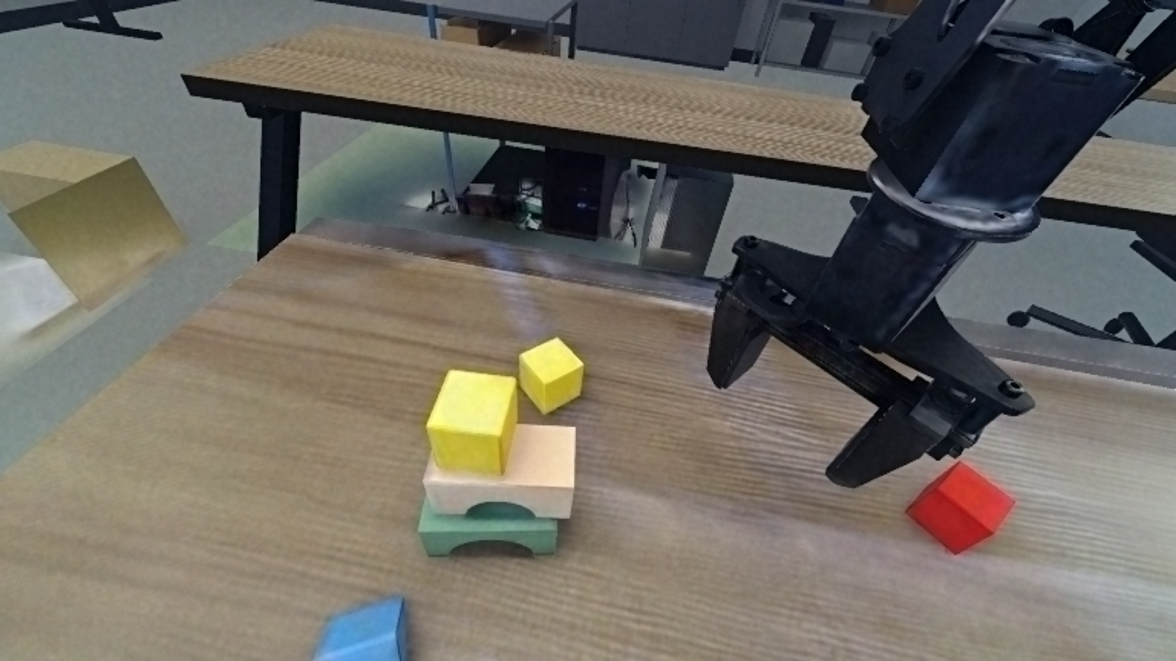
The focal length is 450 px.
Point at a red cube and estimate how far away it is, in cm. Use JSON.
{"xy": [963, 505], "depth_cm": 23.1}
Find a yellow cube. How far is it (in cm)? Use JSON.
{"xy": [539, 371], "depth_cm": 26.8}
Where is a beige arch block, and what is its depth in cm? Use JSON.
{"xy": [550, 446], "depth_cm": 20.0}
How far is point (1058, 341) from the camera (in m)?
0.368
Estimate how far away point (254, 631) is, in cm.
19.2
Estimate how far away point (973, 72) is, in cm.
10.2
